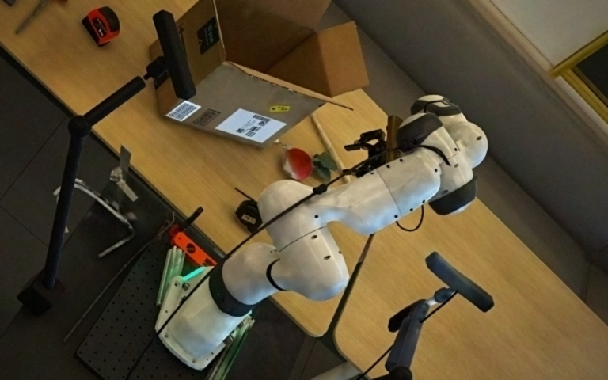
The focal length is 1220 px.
Q: Which is closer to where the photo was taken from, the plush toy near (296, 166) or the spirit level near (195, 257)?
A: Pretty sure it's the spirit level.
Q: the surface at (81, 366) further than 3 meters from cam
A: No.
Q: Compare the surface at (148, 228) with the surface at (44, 308): which one is closer to the camera?
A: The surface at (44, 308) is nearer.
Q: Am I right that the surface at (364, 277) is closer to the camera than the surface at (359, 197), or not?
A: No.
Q: What's nearer the camera in this picture, the surface at (389, 260) or the surface at (126, 137)?
A: It's the surface at (126, 137).
Q: Now find how far the plush toy near (296, 166) is from the surface at (44, 308). I need it in meters.
A: Best guess: 0.96 meters.
